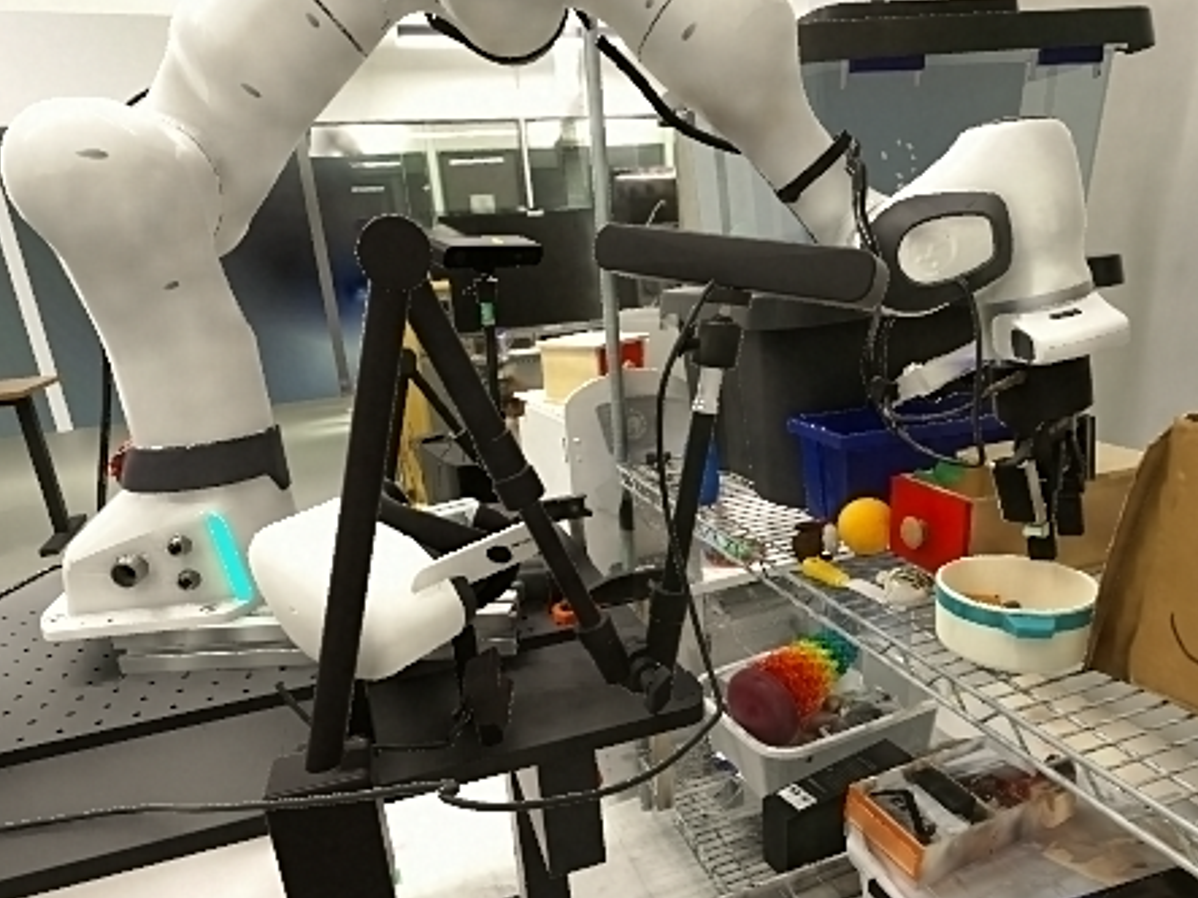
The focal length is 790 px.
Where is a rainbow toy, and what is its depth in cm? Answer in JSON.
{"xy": [782, 680], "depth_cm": 135.3}
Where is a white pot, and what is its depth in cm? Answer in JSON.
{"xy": [1042, 596], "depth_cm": 71.8}
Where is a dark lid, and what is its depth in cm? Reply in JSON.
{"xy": [918, 28], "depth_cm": 88.0}
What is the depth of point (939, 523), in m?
0.80
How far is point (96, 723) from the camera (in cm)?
58.9
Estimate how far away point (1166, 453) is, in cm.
55.4
